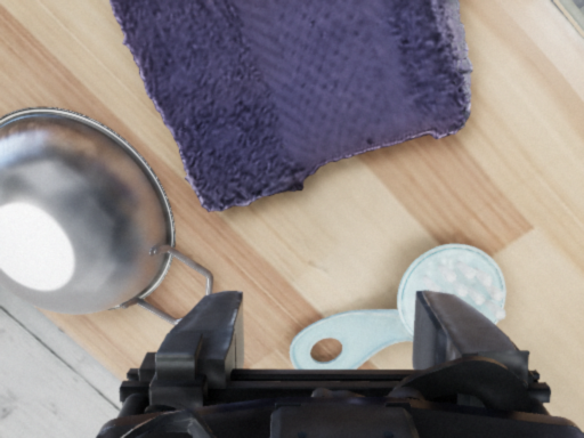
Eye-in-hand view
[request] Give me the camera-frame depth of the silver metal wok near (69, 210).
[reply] 0.232 m
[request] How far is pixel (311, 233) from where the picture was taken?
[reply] 0.246 m
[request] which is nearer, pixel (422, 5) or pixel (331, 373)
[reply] pixel (331, 373)
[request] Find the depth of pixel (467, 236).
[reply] 0.232 m
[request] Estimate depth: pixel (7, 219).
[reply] 0.238 m
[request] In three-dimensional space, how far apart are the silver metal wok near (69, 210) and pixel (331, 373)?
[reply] 0.131 m
